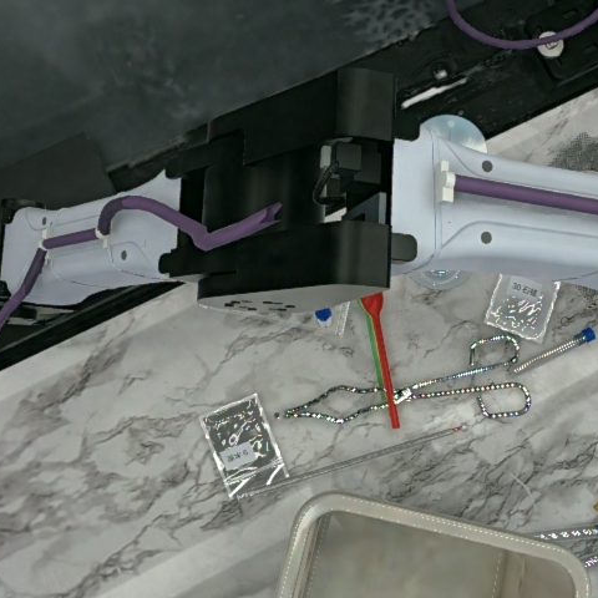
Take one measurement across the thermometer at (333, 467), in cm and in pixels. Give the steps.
True span ≈ 21.5 cm
Edges: (236, 497), (467, 426)
Span in the image = sqrt((467 - 236)^2 + (497 - 426)^2) = 242 px
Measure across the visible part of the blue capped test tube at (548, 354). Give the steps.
True span ≈ 7.7 cm
Edges: (511, 373), (585, 336)
Span in the image = sqrt((585 - 511)^2 + (373 - 336)^2) = 83 px
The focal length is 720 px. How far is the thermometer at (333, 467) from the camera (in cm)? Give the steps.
Depth = focal length * true span / span in the image = 720 * 21.5 / 242 = 64.0 cm
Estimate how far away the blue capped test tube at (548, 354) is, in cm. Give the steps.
Depth = focal length * true span / span in the image = 720 * 7.7 / 83 = 66.8 cm
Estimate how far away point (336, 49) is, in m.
0.707
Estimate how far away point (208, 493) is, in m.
0.646
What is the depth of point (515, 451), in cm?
65.9
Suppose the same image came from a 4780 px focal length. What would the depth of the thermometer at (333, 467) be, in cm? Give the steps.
Depth = focal length * true span / span in the image = 4780 * 21.5 / 242 = 424.7 cm
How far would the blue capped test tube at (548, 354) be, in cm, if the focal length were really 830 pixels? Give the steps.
Depth = focal length * true span / span in the image = 830 * 7.7 / 83 = 77.0 cm
